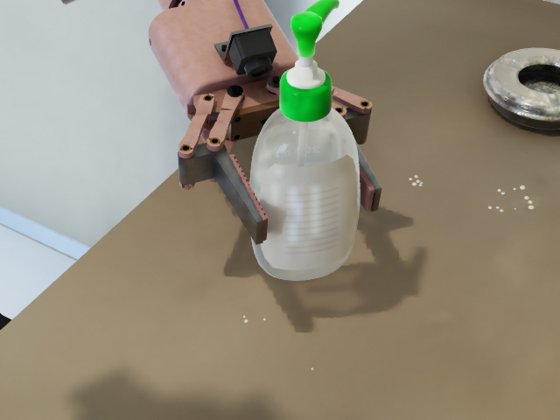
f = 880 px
(1) Say whether the clear soap bottle at (306, 207) sits closer to the lens than the round metal ashtray at (507, 68) does. Reply YES or NO.
Solution: YES
(2) Tell me how far into the scene the spot at (362, 61) sits, measured from the camera. Report lengths in centimeters. Round it.
Solution: about 80 centimeters
(3) From the camera, how far is the spot at (268, 255) in centimeters? Round it.
Solution: about 54 centimeters
(4) Depth to the spot at (177, 87), please. Report lengths in centimeters. Round it.
Solution: about 58 centimeters
(5) What's the distance from my viewpoint to the spot at (437, 96) in centimeters? Round it.
Solution: about 75 centimeters
(6) In this picture, how far from the camera is the spot at (330, 386) in centimeters? Round it.
Solution: about 53 centimeters
